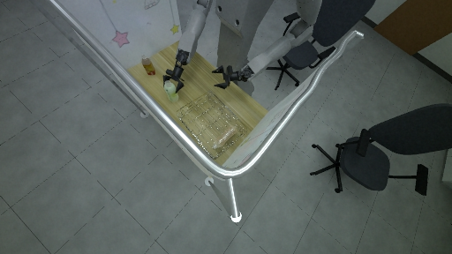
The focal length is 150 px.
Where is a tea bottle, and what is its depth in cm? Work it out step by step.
Pixel: (146, 62)
Opposite edges: (142, 54), (152, 74)
Apparent size = sqrt((152 - 142)^2 + (74 - 54)^2) = 22 px
Real size: about 15.1 cm
Depth = focal length * real size / apparent size = 150 * 15.1 / 22 = 103.0 cm
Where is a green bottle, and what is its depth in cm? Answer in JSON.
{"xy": [169, 87], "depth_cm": 92.7}
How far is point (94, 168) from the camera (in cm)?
151.9
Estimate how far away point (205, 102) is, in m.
1.10
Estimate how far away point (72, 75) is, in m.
1.78
